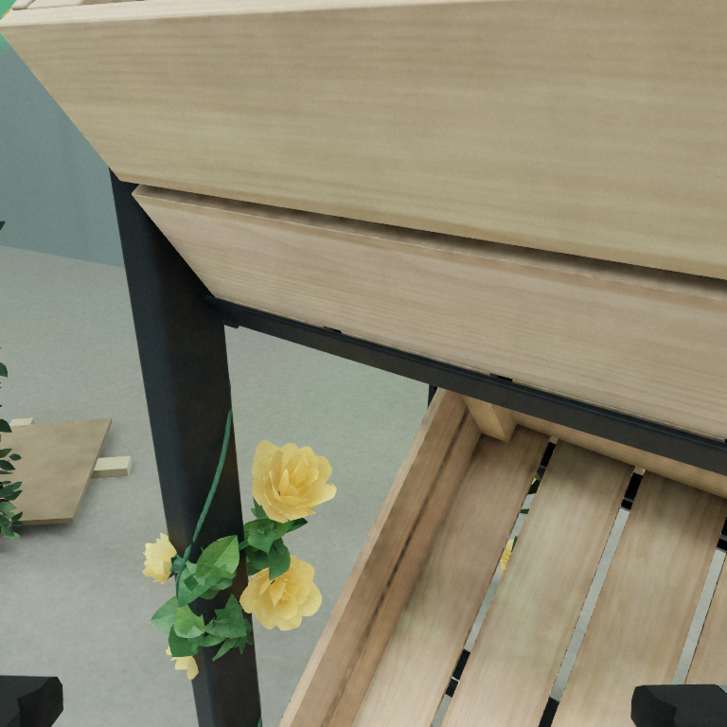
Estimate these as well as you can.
(1) Guess how far the spot at pixel x=372, y=303 is from the lens.
a: 57 centimeters
b: 22 centimeters
c: 36 centimeters
d: 92 centimeters
Solution: b
(2) How far back from the lens is the spot at pixel x=198, y=153?
a: 13 centimeters
b: 20 centimeters
Solution: b
(3) I'm wondering how far the spot at pixel x=383, y=246 is from the spot at pixel x=643, y=651.
a: 22 centimeters
b: 90 centimeters
c: 44 centimeters
d: 11 centimeters
Solution: c
(4) Which sits in front relative to the camera, the spot at pixel x=395, y=269 or the spot at pixel x=643, y=651?
a: the spot at pixel x=395, y=269
b: the spot at pixel x=643, y=651
Solution: a
(5) Could you tell me how far apart the spot at pixel x=395, y=269 and the spot at pixel x=600, y=713 really are?
a: 24 centimeters
b: 44 centimeters
Solution: b
(6) Find the real distance, not the image one, between the spot at pixel x=372, y=303 and the spot at pixel x=198, y=153.
a: 12 centimeters
b: 20 centimeters
c: 5 centimeters
d: 7 centimeters
Solution: d
(7) Give me the range from the camera to the spot at pixel x=383, y=246.
a: 19 centimeters
b: 13 centimeters
Solution: a
